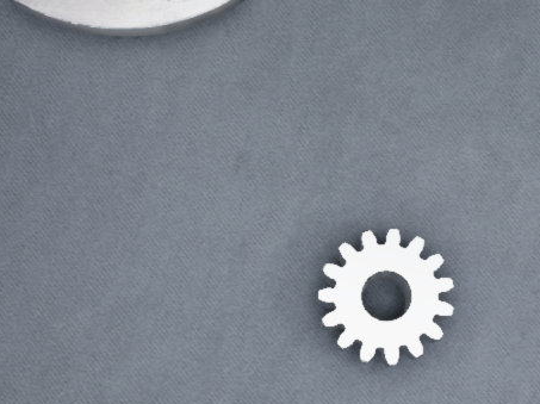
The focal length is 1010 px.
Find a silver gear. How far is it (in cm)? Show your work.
Location: (351, 275)
Edges: (385, 239), (385, 365)
Apparent size = 365 - 239 = 126 px
Actual size ≈ 4.0 cm
Distance = focal length · actual size / apparent size = 1010 · 4.0 / 126 = 32.1 cm
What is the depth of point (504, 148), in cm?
33.9
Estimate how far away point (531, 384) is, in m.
0.332
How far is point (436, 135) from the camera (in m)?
0.339
